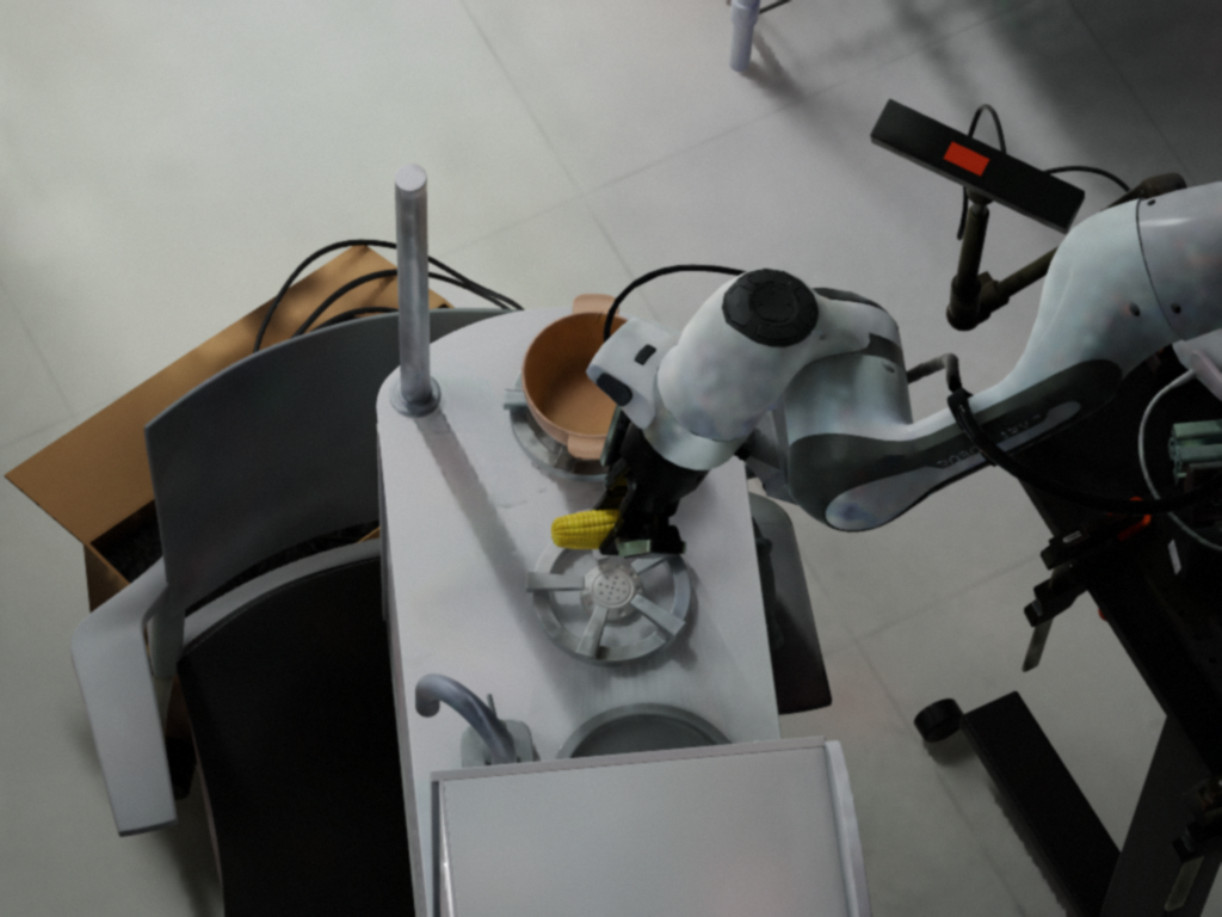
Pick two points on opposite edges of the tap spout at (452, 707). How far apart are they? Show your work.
Actual span: about 9.4 cm
Endpoints: (417, 683), (515, 751)
Apparent span = sqrt((515 - 417)^2 + (751 - 683)^2) = 119 px
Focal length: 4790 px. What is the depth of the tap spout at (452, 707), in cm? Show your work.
Distance = focal length * actual span / apparent span = 4790 * 9.4 / 119 = 378.4 cm
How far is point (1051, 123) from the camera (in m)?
5.247
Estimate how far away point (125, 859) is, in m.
4.787
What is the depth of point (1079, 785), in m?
4.863
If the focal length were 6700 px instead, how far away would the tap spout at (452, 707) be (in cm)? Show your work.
Distance = focal length * actual span / apparent span = 6700 * 9.4 / 119 = 529.2 cm
